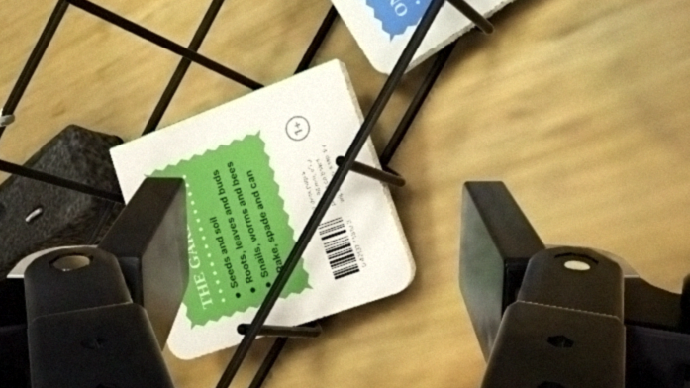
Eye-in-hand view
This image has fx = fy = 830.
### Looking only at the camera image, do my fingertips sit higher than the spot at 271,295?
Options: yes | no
yes

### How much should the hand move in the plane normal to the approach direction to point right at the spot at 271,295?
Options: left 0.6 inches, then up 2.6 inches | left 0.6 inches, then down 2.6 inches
left 0.6 inches, then down 2.6 inches

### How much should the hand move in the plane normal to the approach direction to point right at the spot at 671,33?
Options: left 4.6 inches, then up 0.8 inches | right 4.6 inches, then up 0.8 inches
right 4.6 inches, then up 0.8 inches

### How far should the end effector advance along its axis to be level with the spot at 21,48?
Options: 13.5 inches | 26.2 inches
13.5 inches

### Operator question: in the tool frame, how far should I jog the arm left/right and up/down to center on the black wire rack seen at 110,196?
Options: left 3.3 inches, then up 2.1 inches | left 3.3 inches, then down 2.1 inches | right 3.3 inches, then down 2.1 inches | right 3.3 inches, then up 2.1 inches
left 3.3 inches, then down 2.1 inches

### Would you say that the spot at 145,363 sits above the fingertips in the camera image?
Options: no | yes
no

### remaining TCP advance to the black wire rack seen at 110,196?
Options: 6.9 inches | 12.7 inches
6.9 inches

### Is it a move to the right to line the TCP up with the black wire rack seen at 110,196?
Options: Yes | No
No

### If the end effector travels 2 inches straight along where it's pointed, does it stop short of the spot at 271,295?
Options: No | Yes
Yes

